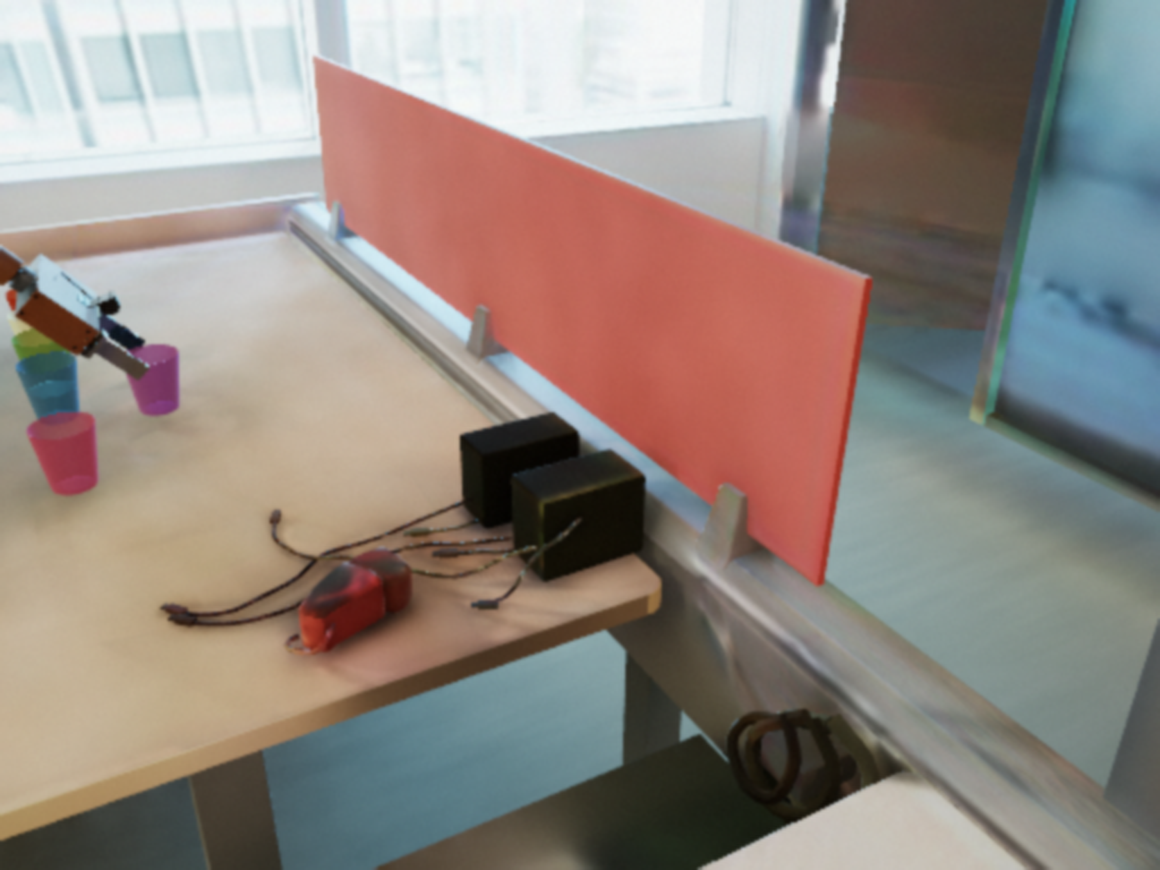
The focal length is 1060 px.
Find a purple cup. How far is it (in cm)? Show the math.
Position in the image: (161, 386)
Edge pixels: (152, 344), (152, 416)
Size in pixels = 416 − 344 = 72 px
Actual size ≈ 10.6 cm
Depth = focal length × actual size ÷ size in pixels = 1060 × 10.6 ÷ 72 = 156.1 cm
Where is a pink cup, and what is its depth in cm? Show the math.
Position in the image: (75, 449)
Edge pixels: (59, 412), (69, 495)
Size in pixels = √((69 − 59)² + (495 − 412)²) = 84 px
Actual size ≈ 10.6 cm
Depth = focal length × actual size ÷ size in pixels = 1060 × 10.6 ÷ 84 = 133.8 cm
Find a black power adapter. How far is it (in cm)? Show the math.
Position in the image: (606, 492)
Edge pixels: (512, 532), (645, 497)
Size in pixels = √((645 − 512)² + (532 − 497)²) = 138 px
Actual size ≈ 15.0 cm
Depth = focal length × actual size ÷ size in pixels = 1060 × 15.0 ÷ 138 = 115.2 cm
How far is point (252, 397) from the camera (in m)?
1.543
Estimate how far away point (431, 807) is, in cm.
181.8
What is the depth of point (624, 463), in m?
1.163
